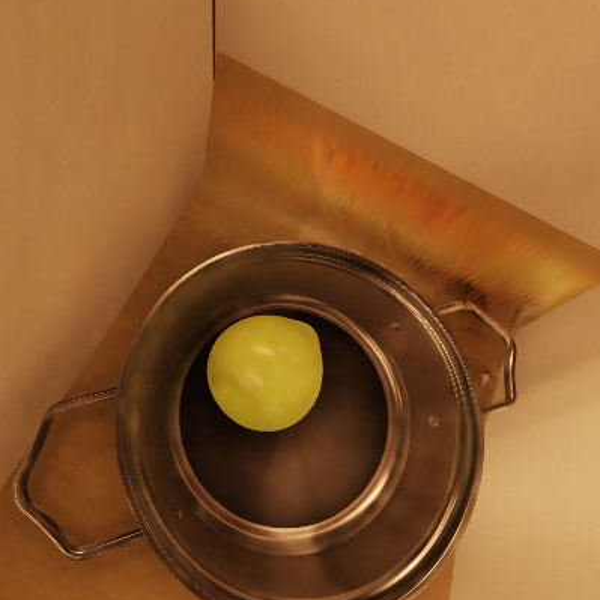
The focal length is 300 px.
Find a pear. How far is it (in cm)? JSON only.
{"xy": [256, 376], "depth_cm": 7.5}
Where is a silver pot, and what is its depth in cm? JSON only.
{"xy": [256, 510], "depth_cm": 9.8}
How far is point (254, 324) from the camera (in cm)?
8.2
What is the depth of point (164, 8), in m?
0.066
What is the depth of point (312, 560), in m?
0.089
